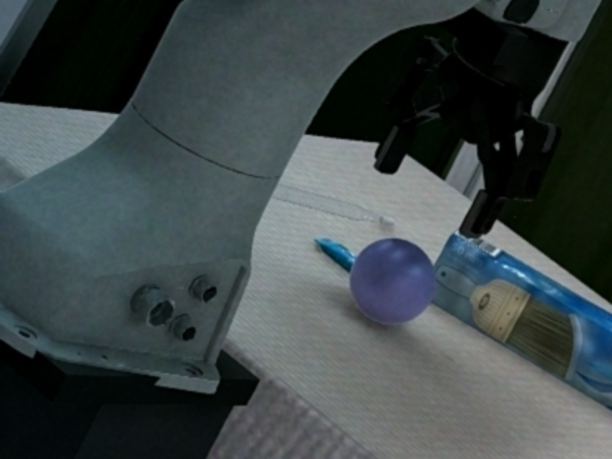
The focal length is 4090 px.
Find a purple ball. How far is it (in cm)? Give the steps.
Position in the image: (405, 286)
Endpoints: (349, 281), (435, 281)
Size in the image = 435 − 349 = 86 px
Physical size ≈ 6.3 cm
Distance = focal length × physical size ÷ size in the image = 4090 × 6.3 ÷ 86 = 299.6 cm
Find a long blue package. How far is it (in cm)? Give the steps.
Position in the image: (479, 271)
Endpoints: (532, 363), (574, 291)
Size in the image = √((574 − 532)² + (363 − 291)²) = 83 px
Physical size ≈ 6.7 cm
Distance = focal length × physical size ÷ size in the image = 4090 × 6.7 ÷ 83 = 330.2 cm
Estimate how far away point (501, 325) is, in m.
3.12
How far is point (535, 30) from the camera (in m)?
2.92
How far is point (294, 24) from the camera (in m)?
2.59
